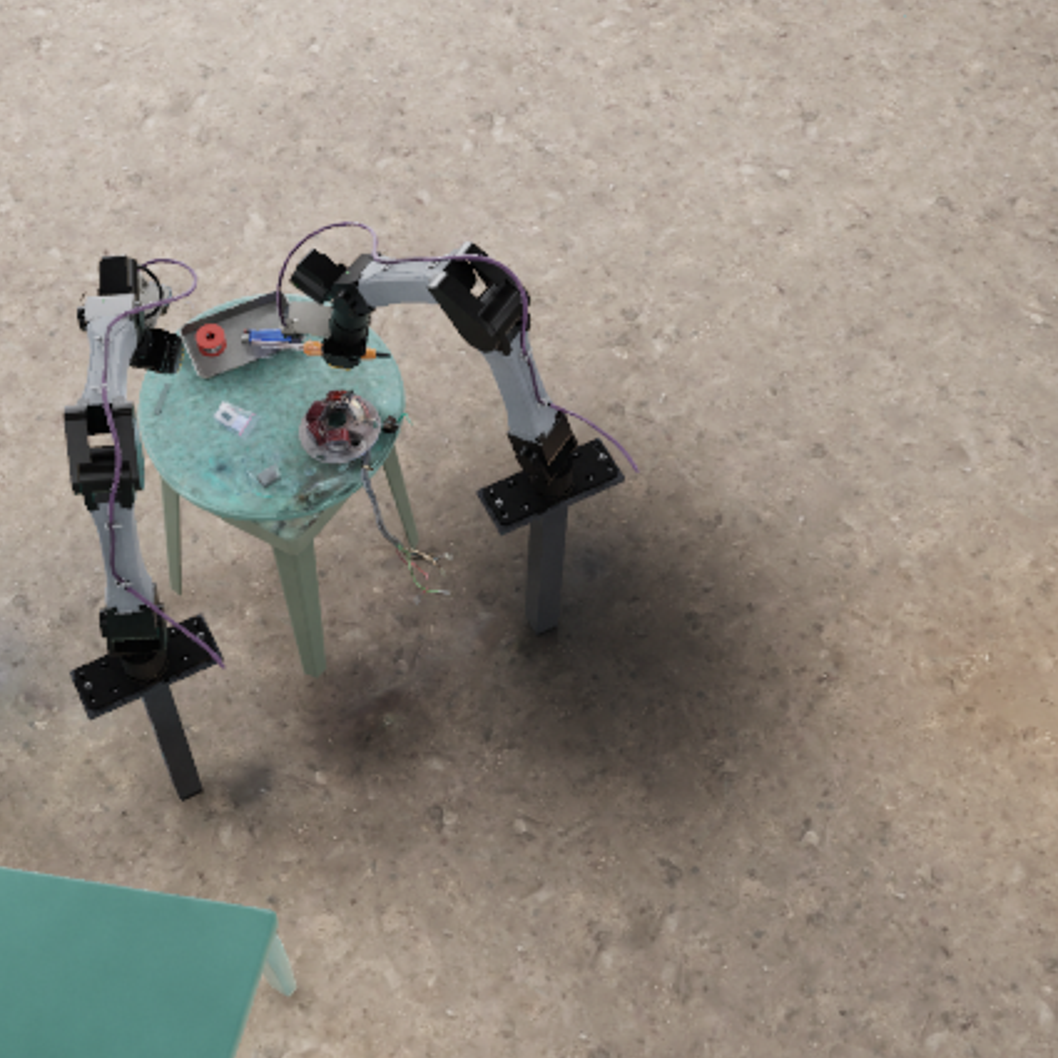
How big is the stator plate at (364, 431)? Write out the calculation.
True size ≈ 11.9 cm
Opposite edges: (311, 455), (365, 400)
Size in pixels = √((365 − 311)² + (455 − 400)²) = 77 px
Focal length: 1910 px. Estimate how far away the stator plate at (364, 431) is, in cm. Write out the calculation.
Depth = focal length × true size ÷ size in pixels = 1910 × 11.9 ÷ 77 = 295.2 cm
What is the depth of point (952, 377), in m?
3.51
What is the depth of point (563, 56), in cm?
398.4
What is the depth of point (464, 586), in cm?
333.3
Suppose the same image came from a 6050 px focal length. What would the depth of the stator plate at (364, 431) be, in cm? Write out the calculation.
Depth = focal length × true size ÷ size in pixels = 6050 × 11.9 ÷ 77 = 935.0 cm
